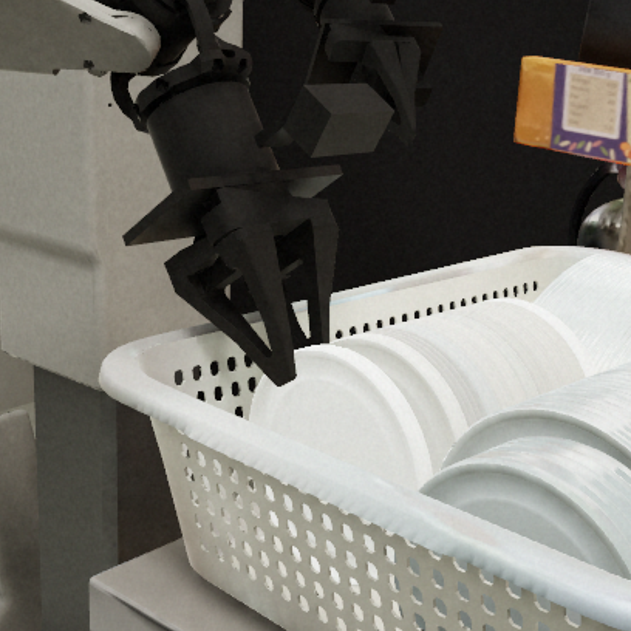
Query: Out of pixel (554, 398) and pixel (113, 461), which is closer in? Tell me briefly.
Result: From the camera's viewpoint, the closer of pixel (554, 398) and pixel (113, 461) is pixel (554, 398).
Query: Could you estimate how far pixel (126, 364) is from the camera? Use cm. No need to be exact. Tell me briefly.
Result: Looking through the camera, pixel (126, 364) is about 52 centimetres away.
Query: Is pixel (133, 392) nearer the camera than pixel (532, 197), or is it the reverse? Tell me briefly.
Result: Between pixel (532, 197) and pixel (133, 392), the nearer to the camera turns out to be pixel (133, 392).
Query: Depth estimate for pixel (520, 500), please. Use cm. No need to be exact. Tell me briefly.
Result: The estimated depth of pixel (520, 500) from the camera is 40 centimetres.
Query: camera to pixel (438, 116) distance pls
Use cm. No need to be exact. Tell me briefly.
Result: The depth of pixel (438, 116) is 215 centimetres.
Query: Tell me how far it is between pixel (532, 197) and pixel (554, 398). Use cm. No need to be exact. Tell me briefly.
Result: Measured in 3D, the distance from pixel (532, 197) to pixel (554, 398) is 164 centimetres.
